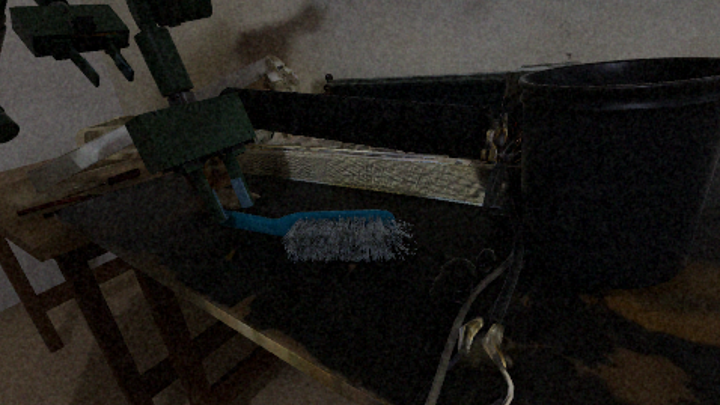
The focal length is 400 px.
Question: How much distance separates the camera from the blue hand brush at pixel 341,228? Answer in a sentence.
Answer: It's about 48.9 cm away.

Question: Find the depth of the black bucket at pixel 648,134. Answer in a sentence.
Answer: I'd say 30.2 cm.

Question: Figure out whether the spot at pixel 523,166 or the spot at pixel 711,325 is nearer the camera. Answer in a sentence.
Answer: That's the spot at pixel 711,325.

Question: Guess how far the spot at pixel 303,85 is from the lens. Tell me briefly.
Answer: Looks like 135.9 cm.

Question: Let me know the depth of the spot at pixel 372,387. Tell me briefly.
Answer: 30.8 cm or so.

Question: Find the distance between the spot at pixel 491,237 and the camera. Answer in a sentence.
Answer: The spot at pixel 491,237 sits about 49.4 cm away.

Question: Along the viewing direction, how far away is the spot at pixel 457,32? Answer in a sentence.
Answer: It's about 97.4 cm away.

